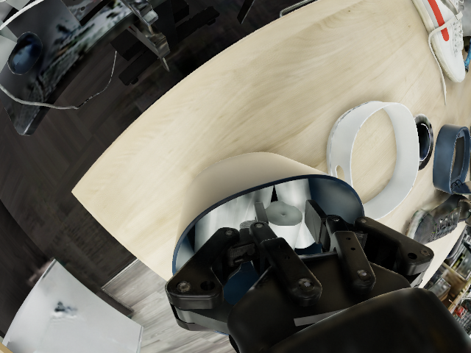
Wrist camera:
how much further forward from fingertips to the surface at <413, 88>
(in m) 0.088
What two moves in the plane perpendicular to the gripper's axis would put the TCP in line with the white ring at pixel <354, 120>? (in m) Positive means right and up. [0.077, 0.078]
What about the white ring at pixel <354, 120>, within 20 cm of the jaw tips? yes
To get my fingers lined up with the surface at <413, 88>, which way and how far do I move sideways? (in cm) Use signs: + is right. 23.0
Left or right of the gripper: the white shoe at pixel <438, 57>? right
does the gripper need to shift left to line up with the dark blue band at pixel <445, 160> no
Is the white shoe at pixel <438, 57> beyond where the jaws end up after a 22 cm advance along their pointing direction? no
